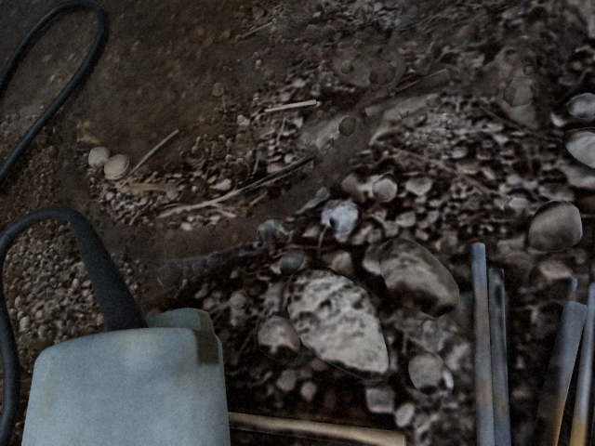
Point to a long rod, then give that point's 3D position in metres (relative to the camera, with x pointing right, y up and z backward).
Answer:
(562, 376), at (0.100, -0.058, -0.145)

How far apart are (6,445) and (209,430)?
14.7cm

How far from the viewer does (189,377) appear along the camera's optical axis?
13.2 centimetres

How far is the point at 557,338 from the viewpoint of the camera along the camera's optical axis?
6.03 inches

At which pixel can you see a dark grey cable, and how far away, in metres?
[111, 303], 0.168 metres

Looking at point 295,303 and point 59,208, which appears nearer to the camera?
point 295,303

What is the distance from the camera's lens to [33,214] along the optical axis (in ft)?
0.754

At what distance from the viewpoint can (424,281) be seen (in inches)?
6.79

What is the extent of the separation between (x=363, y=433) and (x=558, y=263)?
0.111 metres

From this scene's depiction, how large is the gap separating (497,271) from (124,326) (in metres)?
0.164

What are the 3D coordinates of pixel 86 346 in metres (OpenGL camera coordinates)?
(-0.068, -0.040, -0.125)

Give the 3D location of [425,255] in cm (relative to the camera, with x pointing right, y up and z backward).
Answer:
(6.0, -1.5, -17.9)

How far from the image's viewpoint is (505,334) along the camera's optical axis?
0.163 metres

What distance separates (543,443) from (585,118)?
0.154 metres

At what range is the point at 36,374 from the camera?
5.15 inches

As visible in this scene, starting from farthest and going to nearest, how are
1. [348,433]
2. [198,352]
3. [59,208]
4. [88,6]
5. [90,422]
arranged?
[88,6] → [59,208] → [348,433] → [198,352] → [90,422]

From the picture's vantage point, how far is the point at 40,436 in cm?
11.8

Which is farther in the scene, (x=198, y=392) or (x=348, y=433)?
(x=348, y=433)

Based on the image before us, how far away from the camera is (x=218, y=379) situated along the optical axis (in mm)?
145
